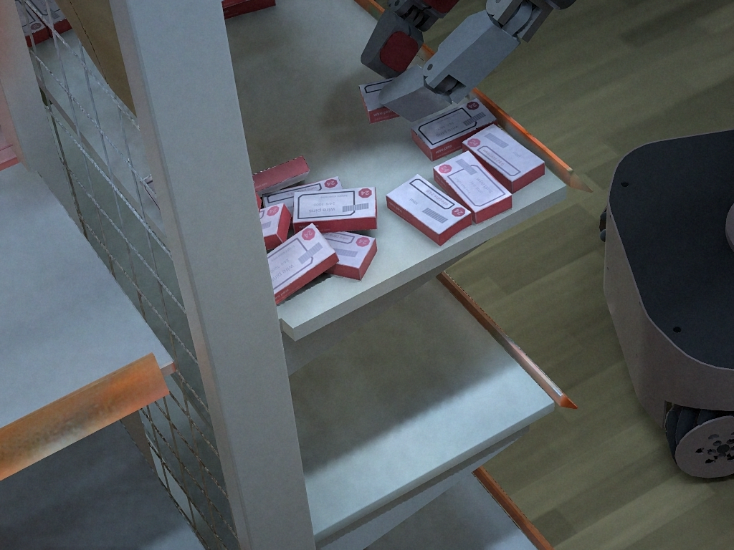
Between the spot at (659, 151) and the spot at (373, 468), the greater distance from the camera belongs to the spot at (659, 151).
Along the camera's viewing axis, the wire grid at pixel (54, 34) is 1.25 m out.
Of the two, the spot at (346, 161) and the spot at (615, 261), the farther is the spot at (615, 261).
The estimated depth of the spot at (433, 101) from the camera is 1.20 m.
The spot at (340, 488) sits 1.40 m from the camera.
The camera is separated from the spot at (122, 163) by 1.31 m.
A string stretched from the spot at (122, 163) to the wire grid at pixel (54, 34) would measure 0.13 m.
